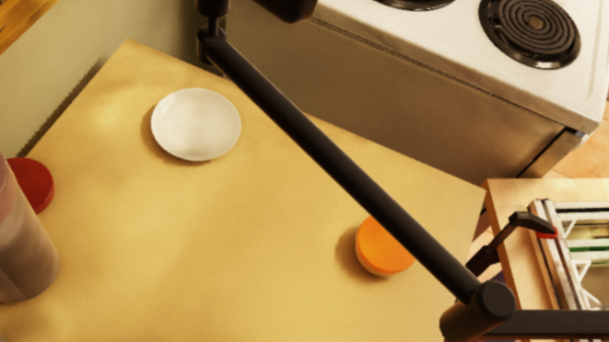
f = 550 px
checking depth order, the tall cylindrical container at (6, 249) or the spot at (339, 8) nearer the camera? The tall cylindrical container at (6, 249) is closest.
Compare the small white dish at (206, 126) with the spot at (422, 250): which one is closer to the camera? Closer: the spot at (422, 250)
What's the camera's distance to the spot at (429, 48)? 85.8 cm or so.
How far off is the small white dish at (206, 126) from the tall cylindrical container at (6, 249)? The distance is about 29.3 cm.
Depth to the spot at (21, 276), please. It's roughly 53.5 cm from the lens.
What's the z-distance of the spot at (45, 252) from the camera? 55.3 cm from the camera.
